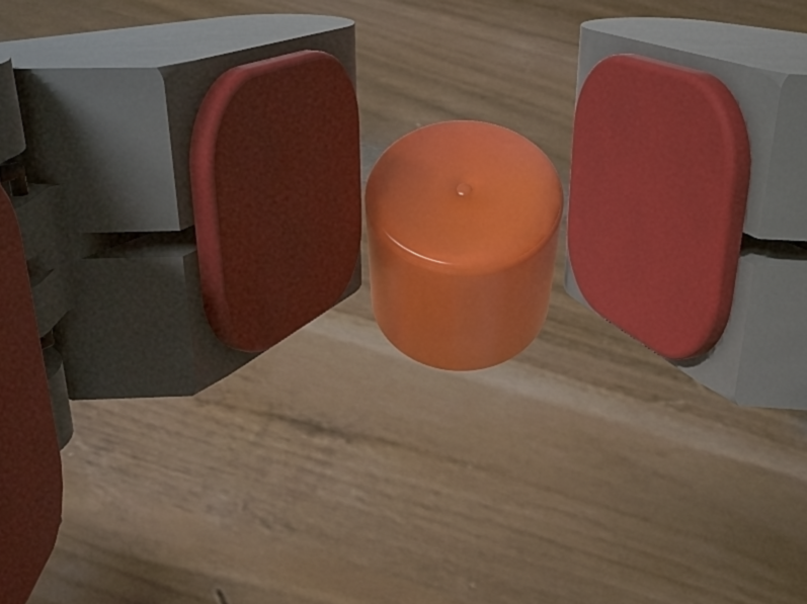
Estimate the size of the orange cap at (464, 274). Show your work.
True size: about 3.5 cm
Edges: (464, 120), (464, 371)
Size in pixels = 371 - 120 = 251 px
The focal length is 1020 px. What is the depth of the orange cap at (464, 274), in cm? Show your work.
Distance = focal length * true size / size in pixels = 1020 * 3.5 / 251 = 14.2 cm
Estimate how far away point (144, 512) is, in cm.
35.4
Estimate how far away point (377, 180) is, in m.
0.137
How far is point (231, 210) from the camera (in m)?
0.105
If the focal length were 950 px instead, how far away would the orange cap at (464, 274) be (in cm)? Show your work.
Distance = focal length * true size / size in pixels = 950 * 3.5 / 251 = 13.2 cm
